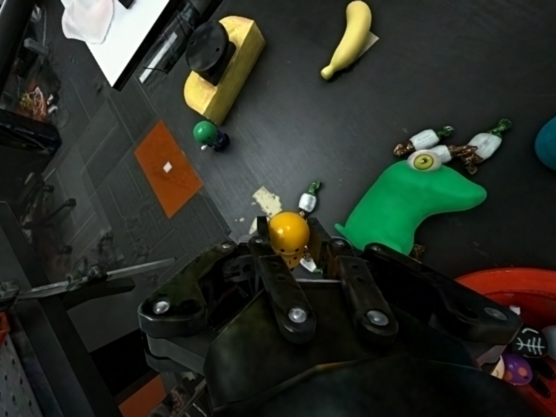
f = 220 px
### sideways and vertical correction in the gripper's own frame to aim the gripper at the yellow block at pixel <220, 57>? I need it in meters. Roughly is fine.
0.07 meters left; 0.16 meters up

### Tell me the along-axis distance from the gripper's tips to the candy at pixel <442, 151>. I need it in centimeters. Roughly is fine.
8 centimeters

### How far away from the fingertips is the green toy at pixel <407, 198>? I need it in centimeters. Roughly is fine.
13 centimeters

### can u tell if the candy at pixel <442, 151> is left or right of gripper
right

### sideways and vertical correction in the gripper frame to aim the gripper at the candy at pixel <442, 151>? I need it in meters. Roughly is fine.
0.18 meters right; 0.05 meters up

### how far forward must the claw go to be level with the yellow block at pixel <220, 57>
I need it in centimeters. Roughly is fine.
19 centimeters

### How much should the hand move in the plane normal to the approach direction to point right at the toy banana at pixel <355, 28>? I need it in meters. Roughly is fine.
0.10 meters right; 0.19 meters up

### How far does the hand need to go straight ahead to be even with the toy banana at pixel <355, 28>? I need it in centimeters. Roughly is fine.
17 centimeters

